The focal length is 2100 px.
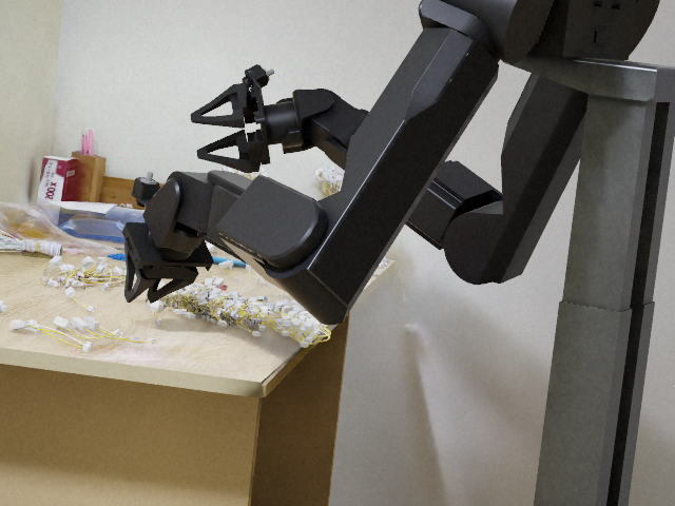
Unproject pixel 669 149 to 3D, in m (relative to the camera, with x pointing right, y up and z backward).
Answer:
(0.397, 0.124, -2.510)

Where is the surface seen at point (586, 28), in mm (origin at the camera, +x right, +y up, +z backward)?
(290, 261, -2437)

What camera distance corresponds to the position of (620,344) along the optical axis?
8.016ft

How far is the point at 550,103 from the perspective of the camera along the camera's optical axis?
8.895ft

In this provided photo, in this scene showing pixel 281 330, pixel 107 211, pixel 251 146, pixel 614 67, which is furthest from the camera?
pixel 107 211

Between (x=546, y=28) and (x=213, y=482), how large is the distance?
2.123ft

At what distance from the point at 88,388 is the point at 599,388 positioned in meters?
0.595

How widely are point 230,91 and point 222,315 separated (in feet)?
1.261

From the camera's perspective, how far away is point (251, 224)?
2.240m

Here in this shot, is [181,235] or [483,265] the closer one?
[181,235]

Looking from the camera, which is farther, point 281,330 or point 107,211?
point 107,211

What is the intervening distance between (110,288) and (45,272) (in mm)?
129

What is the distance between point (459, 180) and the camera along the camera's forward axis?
2.871 m

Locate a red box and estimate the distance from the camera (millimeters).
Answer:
(59, 166), 3458 millimeters

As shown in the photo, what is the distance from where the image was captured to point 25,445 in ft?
8.065

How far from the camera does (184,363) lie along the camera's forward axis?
7.787 feet

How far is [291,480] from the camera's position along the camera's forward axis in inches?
128.33

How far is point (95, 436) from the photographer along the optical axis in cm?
244.6
